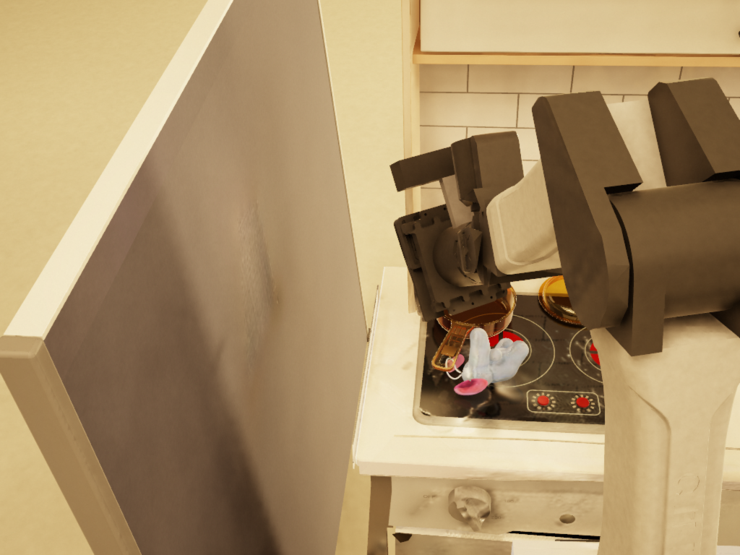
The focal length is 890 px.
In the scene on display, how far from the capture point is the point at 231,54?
97.5 centimetres

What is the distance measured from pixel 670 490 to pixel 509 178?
326 millimetres

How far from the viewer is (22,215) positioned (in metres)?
2.338

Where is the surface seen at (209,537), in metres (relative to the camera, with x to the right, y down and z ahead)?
(-0.157, 0.254, 0.870)

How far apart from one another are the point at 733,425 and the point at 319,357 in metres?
0.718

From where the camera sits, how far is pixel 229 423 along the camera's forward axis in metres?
0.941

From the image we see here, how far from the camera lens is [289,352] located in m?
1.212

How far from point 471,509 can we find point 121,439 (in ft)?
1.079

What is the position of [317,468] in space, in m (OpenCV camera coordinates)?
(-0.081, 0.296, 1.378)

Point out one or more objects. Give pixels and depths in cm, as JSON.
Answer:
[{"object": "stove knob", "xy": [465, 507], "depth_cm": 81.0}, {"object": "blue animal toy", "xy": [507, 356], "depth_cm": 85.2}]

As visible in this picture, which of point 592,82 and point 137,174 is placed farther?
point 592,82

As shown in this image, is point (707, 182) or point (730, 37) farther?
point (730, 37)

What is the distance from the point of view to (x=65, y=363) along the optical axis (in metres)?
0.591

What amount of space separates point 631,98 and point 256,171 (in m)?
0.444

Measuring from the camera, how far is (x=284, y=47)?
47.95 inches

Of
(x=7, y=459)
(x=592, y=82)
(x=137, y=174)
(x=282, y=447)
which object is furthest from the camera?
(x=7, y=459)

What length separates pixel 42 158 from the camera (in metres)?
2.559

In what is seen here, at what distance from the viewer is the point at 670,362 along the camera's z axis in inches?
16.33
